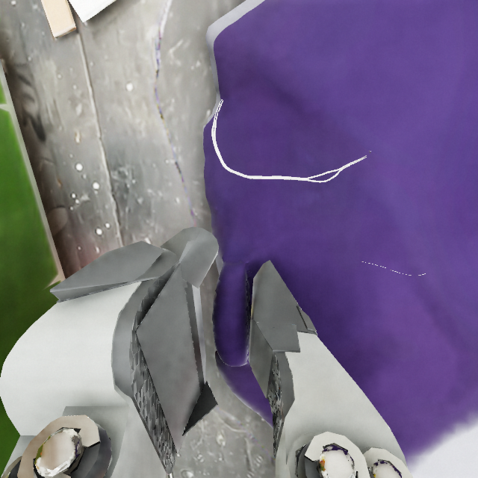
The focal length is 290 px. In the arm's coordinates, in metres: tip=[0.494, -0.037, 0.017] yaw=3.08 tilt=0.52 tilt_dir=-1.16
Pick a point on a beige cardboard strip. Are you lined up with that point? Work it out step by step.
Beige cardboard strip: at (55, 17)
Spot straight below the gripper: (247, 264)
Error right in the picture ≈ -0.074 m
Error up in the picture ≈ 0.093 m
Picture right, in the arm's axes = (cos(yaw), sin(yaw)) = (cos(3.08), sin(3.08)) = (-0.998, 0.062)
Picture up, in the arm's axes = (-sin(yaw), cos(yaw)) = (-0.062, -0.998)
Move = error right · picture right + error up · picture up = -0.074 · (-0.998, 0.062) + 0.093 · (-0.062, -0.998) = (0.068, -0.097) m
Goal = tip + move = (0.494, -0.037) + (0.068, -0.097) = (0.562, -0.134) m
Length of the move = √(0.068² + (-0.097)²) = 0.118 m
Lined up (within 0.02 m)? 0.118 ≥ 0.02, so no
